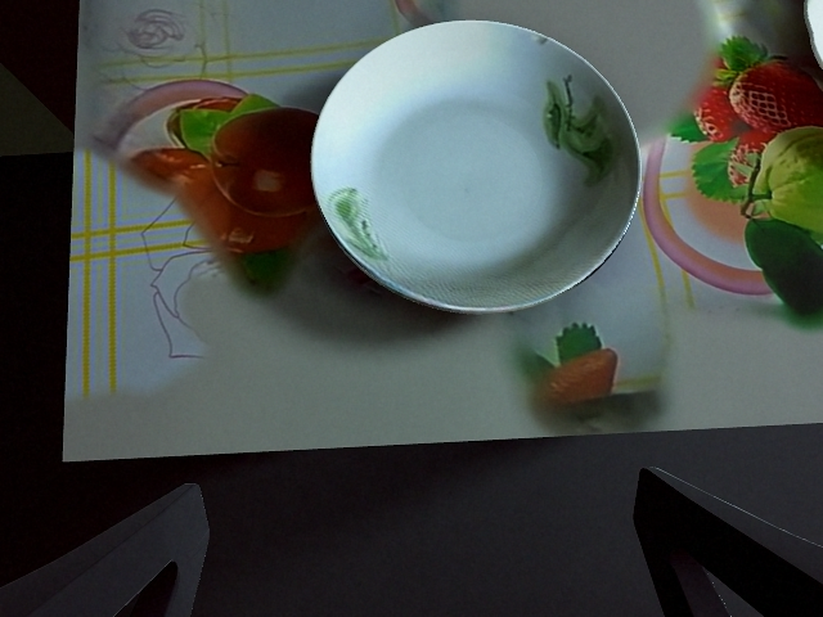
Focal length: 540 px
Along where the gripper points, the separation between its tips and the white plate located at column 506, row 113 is 228 mm.
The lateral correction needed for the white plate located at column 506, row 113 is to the right.
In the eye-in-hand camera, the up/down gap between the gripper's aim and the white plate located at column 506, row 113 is 65 mm up.
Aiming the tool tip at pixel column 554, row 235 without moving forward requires 73 mm to the right and 9 mm up.
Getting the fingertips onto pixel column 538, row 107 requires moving 71 mm to the right, 69 mm up and 225 mm forward.
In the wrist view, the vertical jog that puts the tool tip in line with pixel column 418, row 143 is 50 mm up.
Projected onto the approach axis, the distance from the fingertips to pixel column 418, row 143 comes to 220 mm.
